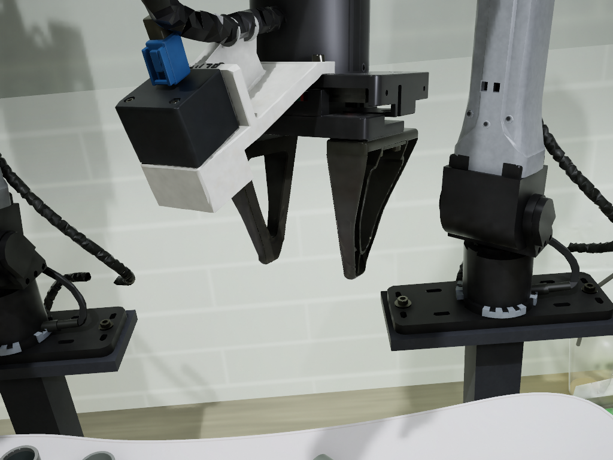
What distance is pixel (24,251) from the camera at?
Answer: 56.7 cm
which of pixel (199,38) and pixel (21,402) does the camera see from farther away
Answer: Pixel (21,402)
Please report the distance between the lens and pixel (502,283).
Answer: 57.6 cm
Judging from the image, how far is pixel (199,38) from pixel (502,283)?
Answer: 41.8 cm
